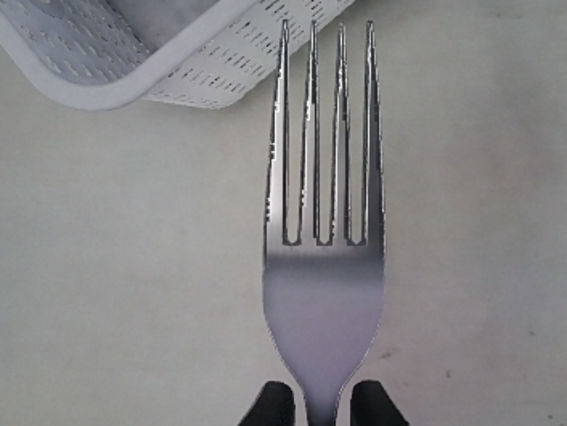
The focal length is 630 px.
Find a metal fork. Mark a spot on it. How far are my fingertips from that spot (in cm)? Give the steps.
Where the fingertips would meet: at (321, 422), depth: about 12.0 cm
Metal fork: at (304, 294), depth: about 12.3 cm
Forward = object depth - fingertip depth = 12.3 - 12.0 = 0.3 cm
Right of the fingertips: about -0.3 cm
Down from the fingertips: about -2.4 cm
Distance = sqrt(forward^2 + right^2 + down^2) = sqrt(0.3^2 + (-0.3)^2 + (-2.4)^2) = 2.4 cm
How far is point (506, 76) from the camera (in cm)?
22.0
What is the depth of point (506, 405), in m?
0.226
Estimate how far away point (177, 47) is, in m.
0.137
